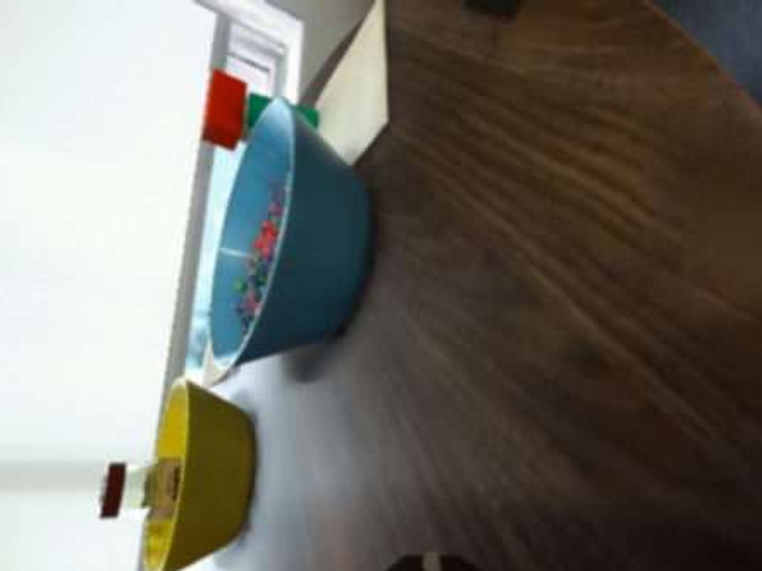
Prompt: From the image, estimate how long the red block really is. I need it in cm. Just the number.
Response: 6.4

